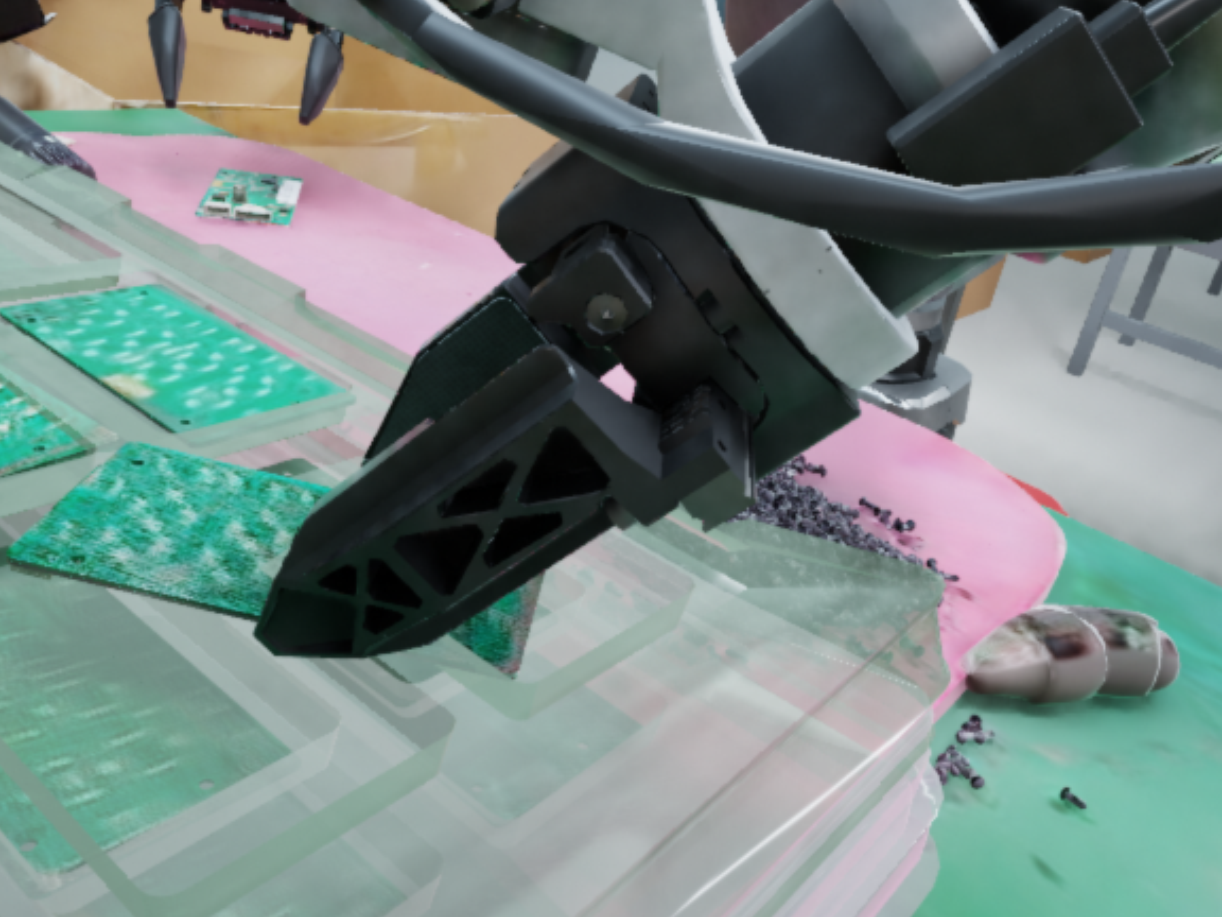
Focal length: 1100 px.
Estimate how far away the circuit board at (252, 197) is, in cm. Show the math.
Actual span ~ 4.8 cm
Edge pixels: (206, 191), (296, 203)
Span in the image = sqrt((296 - 206)**2 + (203 - 191)**2) = 91 px
Depth = focal length * actual span / span in the image = 1100 * 4.8 / 91 = 58.0 cm
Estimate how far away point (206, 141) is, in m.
0.710
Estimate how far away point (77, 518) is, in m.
0.208
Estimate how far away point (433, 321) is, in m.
0.504
